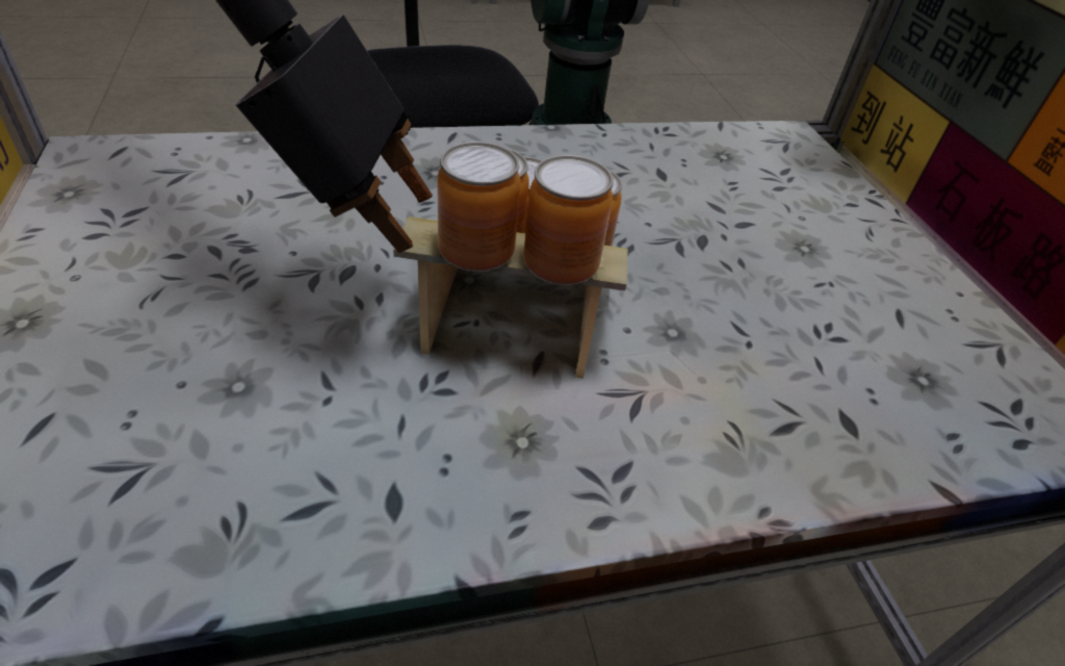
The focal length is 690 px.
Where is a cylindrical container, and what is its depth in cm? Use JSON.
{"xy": [576, 191], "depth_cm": 52.3}
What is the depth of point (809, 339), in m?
0.745
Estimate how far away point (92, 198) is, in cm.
81.3
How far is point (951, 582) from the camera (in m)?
1.390
